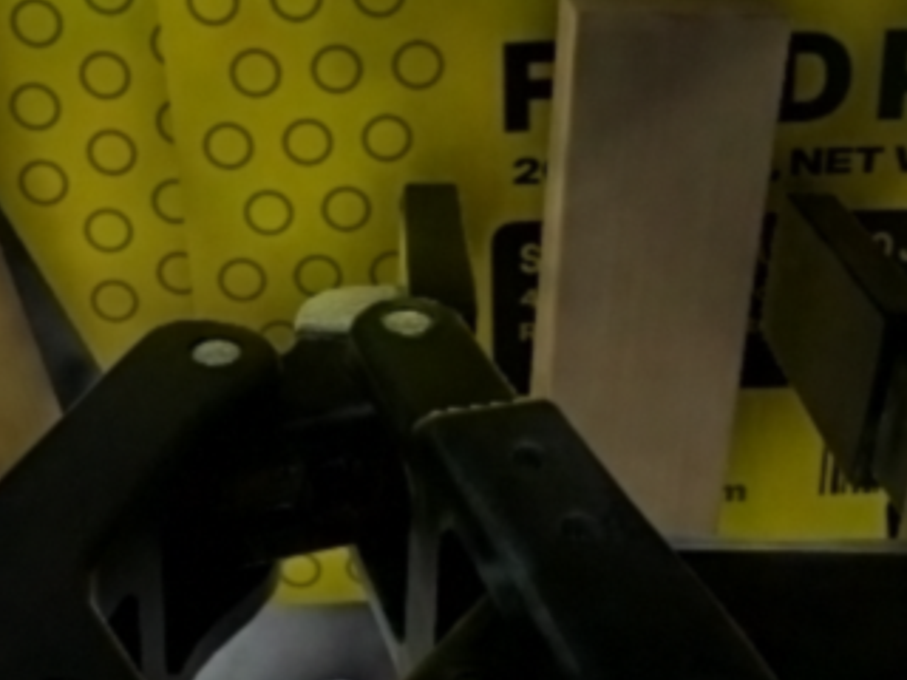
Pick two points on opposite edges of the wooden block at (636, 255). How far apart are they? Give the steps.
Physical span ≈ 2.7 cm
Edge pixels: (541, 248), (756, 264)
Apparent span = √((756 − 541)² + (264 − 248)²) = 216 px
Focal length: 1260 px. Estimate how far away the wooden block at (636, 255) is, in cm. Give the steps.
Depth = focal length × physical span / apparent span = 1260 × 2.7 / 216 = 15.8 cm
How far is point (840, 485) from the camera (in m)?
0.186
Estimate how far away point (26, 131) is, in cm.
16.7
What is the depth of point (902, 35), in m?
0.162
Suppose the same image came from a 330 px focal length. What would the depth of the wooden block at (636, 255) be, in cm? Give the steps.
Depth = focal length × physical span / apparent span = 330 × 2.7 / 216 = 4.1 cm
